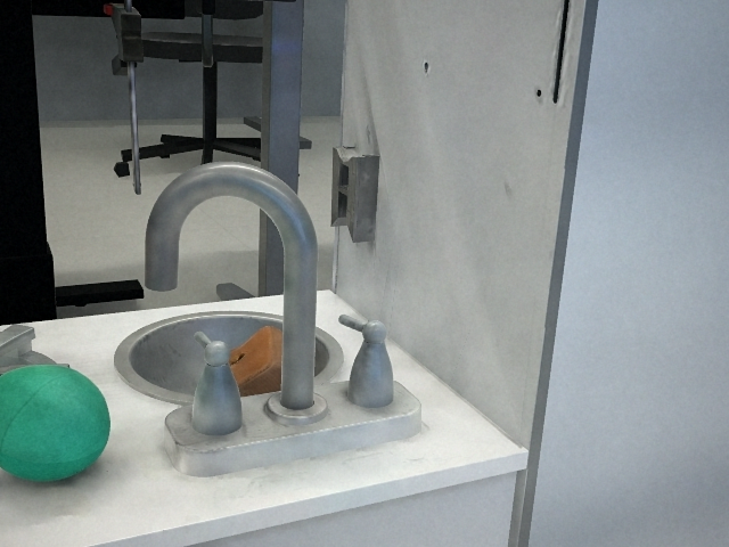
| the faucet handle at pixel 207,418 observed depth | 49.6 centimeters |
| the spot at 38,540 observed depth | 42.6 centimeters |
| the grey faucet spout at pixel 199,178 observed depth | 48.3 centimeters |
| the green plush toy at pixel 63,417 observed depth | 44.7 centimeters |
| the spot at 565,375 observed depth | 54.3 centimeters |
| the spot at 527,66 observed depth | 49.6 centimeters |
| the spot at 289,78 observed depth | 155.8 centimeters |
| measured depth of the spot at 383,523 | 51.0 centimeters |
